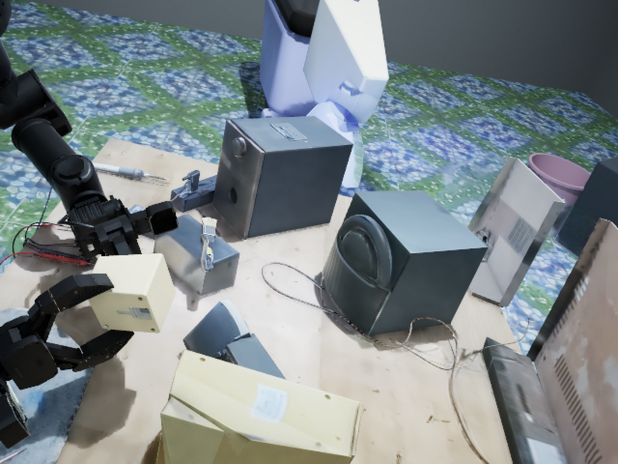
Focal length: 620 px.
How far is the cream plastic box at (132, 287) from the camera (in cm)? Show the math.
Physical size: about 11.2 cm
Opposite edges: (129, 330), (135, 254)
Size in pixels = sqrt((135 - 129)^2 + (330 - 254)^2) = 76 px
Distance = focal length * physical size / size in pixels = 620 * 11.2 / 76 = 91.4 cm
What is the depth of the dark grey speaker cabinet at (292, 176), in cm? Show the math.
Physical size: about 30.0 cm
Opposite edges: (216, 180), (344, 174)
Size in pixels = sqrt((344 - 216)^2 + (180 - 174)^2) = 128 px
Distance = focal length * physical size / size in pixels = 620 * 30.0 / 128 = 145.3 cm
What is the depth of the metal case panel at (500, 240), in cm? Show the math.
Physical size: about 30.7 cm
Opposite edges: (471, 295), (537, 175)
Size in pixels = sqrt((537 - 471)^2 + (295 - 175)^2) = 137 px
Distance = focal length * physical size / size in pixels = 620 * 30.7 / 137 = 138.9 cm
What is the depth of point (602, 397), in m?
1.01
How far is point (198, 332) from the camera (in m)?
1.06
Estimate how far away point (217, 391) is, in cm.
82.4
